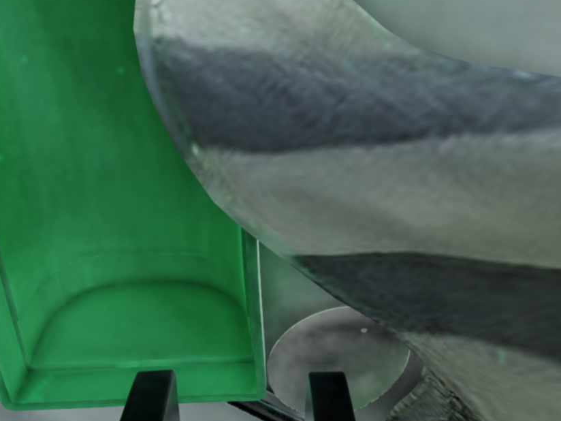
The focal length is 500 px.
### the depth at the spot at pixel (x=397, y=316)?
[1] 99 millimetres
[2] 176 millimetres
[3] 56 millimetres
[1] 99 millimetres

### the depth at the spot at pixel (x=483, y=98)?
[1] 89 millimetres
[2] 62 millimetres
[2] 62 millimetres

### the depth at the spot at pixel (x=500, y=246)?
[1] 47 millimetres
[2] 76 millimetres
[2] 76 millimetres

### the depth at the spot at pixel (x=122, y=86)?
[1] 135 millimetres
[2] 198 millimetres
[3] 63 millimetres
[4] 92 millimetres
[1] 135 millimetres

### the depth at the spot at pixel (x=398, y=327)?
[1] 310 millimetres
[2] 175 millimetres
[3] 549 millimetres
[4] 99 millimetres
[4] 99 millimetres

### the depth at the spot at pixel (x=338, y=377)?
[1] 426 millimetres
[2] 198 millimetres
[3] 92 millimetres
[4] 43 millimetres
[3] 92 millimetres

